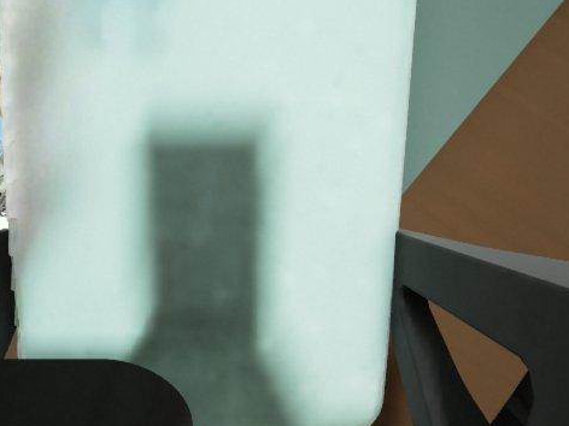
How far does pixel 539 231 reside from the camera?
0.212m

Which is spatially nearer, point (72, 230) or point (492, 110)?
point (72, 230)

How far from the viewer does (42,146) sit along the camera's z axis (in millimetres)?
100

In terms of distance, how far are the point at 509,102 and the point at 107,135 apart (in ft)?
0.534

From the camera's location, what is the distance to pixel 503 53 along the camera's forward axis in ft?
0.480

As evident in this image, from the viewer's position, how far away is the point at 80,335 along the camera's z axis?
107 mm

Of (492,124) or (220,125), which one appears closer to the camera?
(220,125)

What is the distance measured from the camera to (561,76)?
204 millimetres

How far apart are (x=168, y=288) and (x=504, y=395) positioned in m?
0.175

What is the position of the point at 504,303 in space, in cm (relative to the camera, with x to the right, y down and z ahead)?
(2.6, 1.1, 6.3)

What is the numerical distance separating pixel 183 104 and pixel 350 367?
0.211ft

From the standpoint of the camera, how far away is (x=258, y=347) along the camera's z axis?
0.109m

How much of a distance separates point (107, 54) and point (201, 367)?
0.066 meters

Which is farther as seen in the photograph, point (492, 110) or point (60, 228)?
point (492, 110)

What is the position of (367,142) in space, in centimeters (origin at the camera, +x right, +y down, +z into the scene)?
(1.6, -1.4, 10.2)

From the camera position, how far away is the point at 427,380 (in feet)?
0.307

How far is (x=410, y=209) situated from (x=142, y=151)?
13.4 centimetres

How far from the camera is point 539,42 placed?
0.202 metres

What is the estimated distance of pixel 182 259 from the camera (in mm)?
105

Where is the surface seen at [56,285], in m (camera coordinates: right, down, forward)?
(-0.047, 0.015, 0.105)
